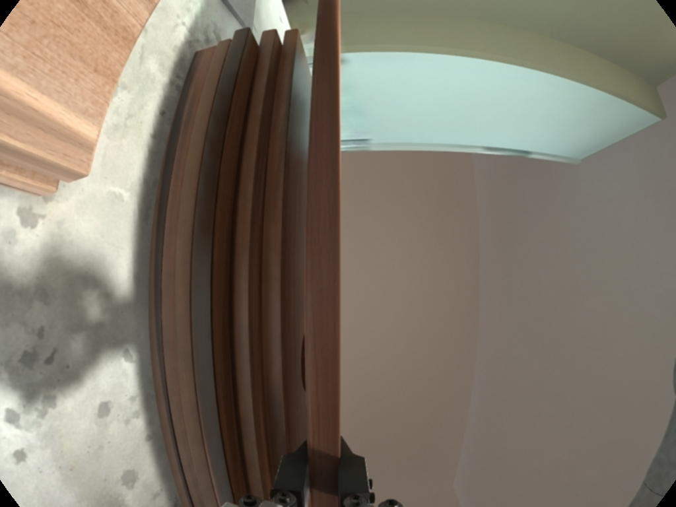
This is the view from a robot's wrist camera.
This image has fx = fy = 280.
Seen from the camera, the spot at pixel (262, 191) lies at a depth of 0.193 meters.
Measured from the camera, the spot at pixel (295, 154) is 0.229 meters away.
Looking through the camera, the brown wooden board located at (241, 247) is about 0.171 meters away.
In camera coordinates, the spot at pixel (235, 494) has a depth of 0.133 meters.
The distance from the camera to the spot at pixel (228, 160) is 0.168 meters.
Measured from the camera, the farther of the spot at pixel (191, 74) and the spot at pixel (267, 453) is the spot at pixel (191, 74).
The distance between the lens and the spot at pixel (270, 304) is 0.186 meters.
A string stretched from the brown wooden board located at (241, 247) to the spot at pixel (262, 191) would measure 0.046 meters.
